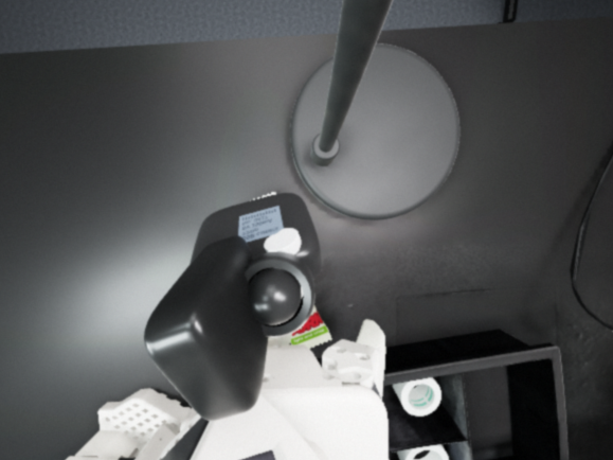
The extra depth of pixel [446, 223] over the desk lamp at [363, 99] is 1.5 in.
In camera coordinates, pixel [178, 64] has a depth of 7.8 in.
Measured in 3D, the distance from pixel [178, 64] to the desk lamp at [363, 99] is 7.1 in.
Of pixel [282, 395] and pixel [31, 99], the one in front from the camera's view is pixel [282, 395].
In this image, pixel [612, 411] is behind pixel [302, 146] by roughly 2.5 in.
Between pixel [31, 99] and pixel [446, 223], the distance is 16.7 in.
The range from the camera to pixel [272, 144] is 8.3 in.
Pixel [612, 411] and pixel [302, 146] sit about 18.4 in from each other.
